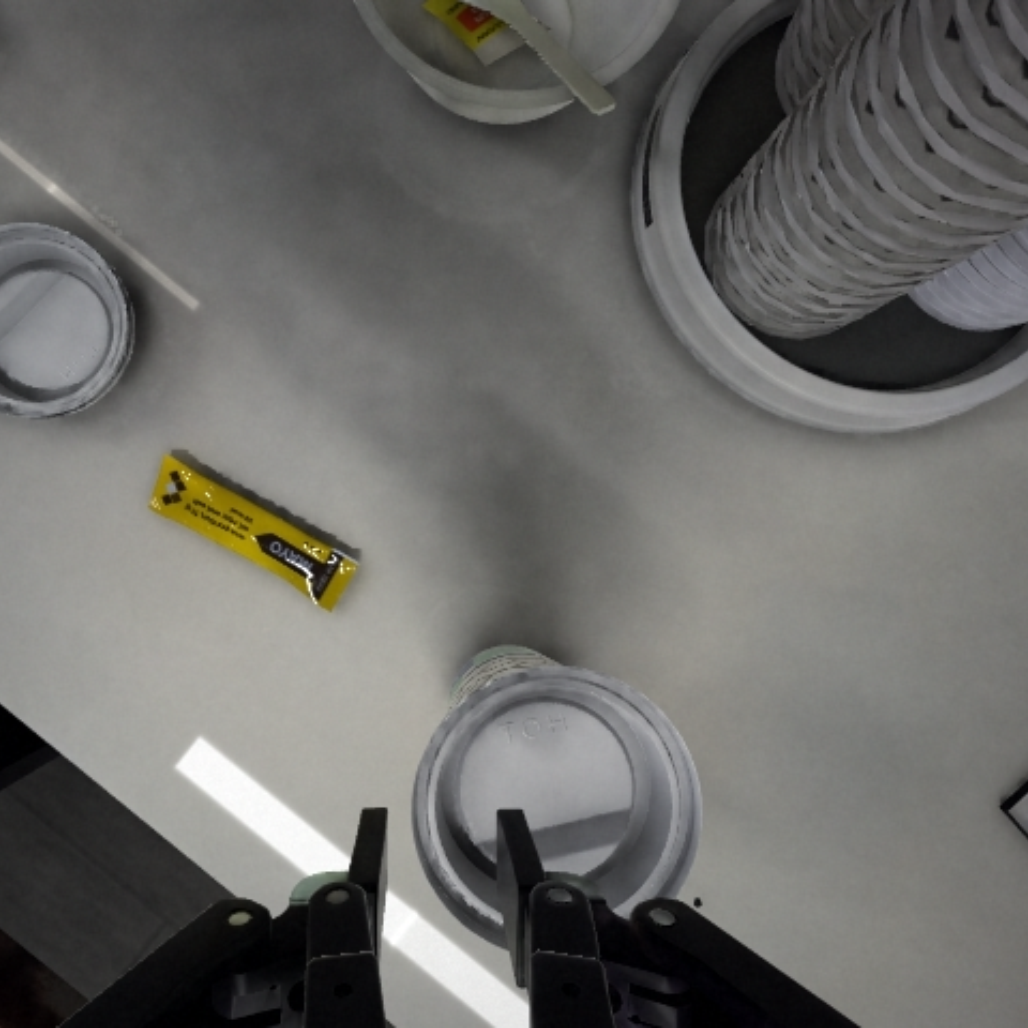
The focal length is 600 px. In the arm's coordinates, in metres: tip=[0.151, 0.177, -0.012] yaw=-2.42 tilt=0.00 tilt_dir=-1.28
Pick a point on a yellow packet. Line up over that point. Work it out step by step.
Yellow packet: at (335, 568)
Spot straight below the gripper: (439, 782)
Gap right in the picture ≈ -0.050 m
Gap up in the picture ≈ 0.066 m
Picture right, in the arm's axes = (cos(yaw), sin(yaw)) = (cos(-2.42), sin(-2.42)) = (-0.751, -0.661)
Picture up, in the arm's axes = (-sin(yaw), cos(yaw)) = (0.661, -0.751)
Move = gap right × picture right + gap up × picture up = -0.050 × (-0.751, -0.661) + 0.066 × (0.661, -0.751) = (0.081, -0.017) m
Target = tip + move = (0.151, 0.177) + (0.081, -0.017) = (0.232, 0.160) m
Length of the move = √(0.081² + (-0.017)²) = 0.083 m
Lined up already (within 0.02 m)? 0.083 ≥ 0.02, so no
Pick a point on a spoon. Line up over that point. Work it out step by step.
Spoon: at (594, 99)
Spot straight below the gripper: (439, 782)
Gap right in the picture ≈ 0.065 m
Gap up in the picture ≈ 0.262 m
Picture right, in the arm's axes = (cos(yaw), sin(yaw)) = (cos(-2.42), sin(-2.42)) = (-0.751, -0.661)
Picture up, in the arm's axes = (-sin(yaw), cos(yaw)) = (0.661, -0.751)
Move = gap right × picture right + gap up × picture up = 0.065 × (-0.751, -0.661) + 0.262 × (0.661, -0.751) = (0.124, -0.240) m
Target = tip + move = (0.151, 0.177) + (0.124, -0.240) = (0.275, -0.063) m
Length of the move = √(0.124² + (-0.240)²) = 0.270 m
Lined up already (within 0.02 m)? 0.270 ≥ 0.02, so no
